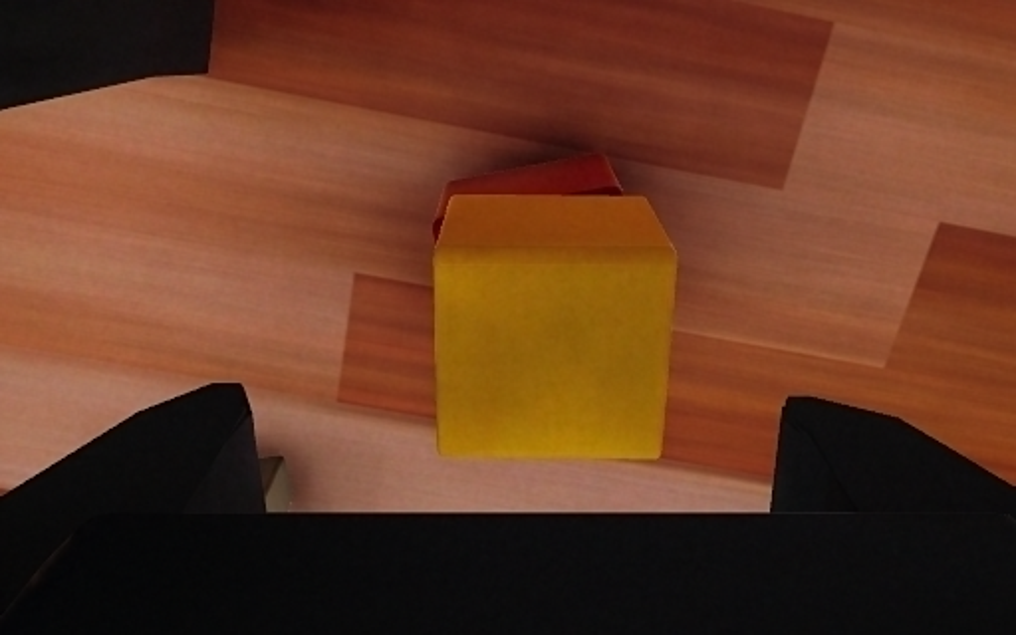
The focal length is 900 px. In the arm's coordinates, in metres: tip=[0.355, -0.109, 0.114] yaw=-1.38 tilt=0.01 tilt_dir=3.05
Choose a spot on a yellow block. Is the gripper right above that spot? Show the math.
Yellow block: at (566, 324)
Where the gripper would land: (519, 399)
Offset right in the picture ~ 0.006 m
Offset up in the picture ~ 0.010 m
Picture right, in the arm's axes = (cos(yaw), sin(yaw)) = (cos(-1.38), sin(-1.38)) = (0.190, -0.982)
Picture up, in the arm's axes = (-sin(yaw), cos(yaw)) = (0.982, 0.190)
Move = offset right * picture right + offset up * picture up = 0.006 * (0.190, -0.982) + 0.010 * (0.982, 0.190) = (0.011, -0.004) m
Goal = tip + move = (0.355, -0.109) + (0.011, -0.004) = (0.366, -0.113) m
Length of the move = sqrt(0.011**2 + (-0.004)**2) = 0.012 m
Lined up (within 0.02 m)? 0.012 < 0.02, so yes
